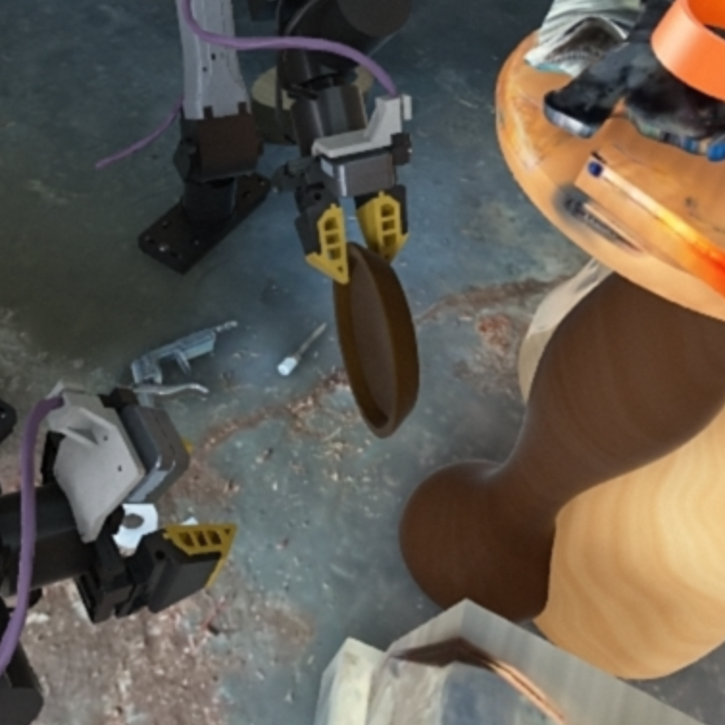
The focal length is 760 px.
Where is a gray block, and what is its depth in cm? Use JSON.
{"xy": [464, 720], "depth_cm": 46.4}
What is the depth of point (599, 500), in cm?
65.7
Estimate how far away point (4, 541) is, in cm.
40.5
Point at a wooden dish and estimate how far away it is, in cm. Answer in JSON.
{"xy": [372, 320], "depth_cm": 63.0}
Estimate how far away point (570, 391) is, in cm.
49.7
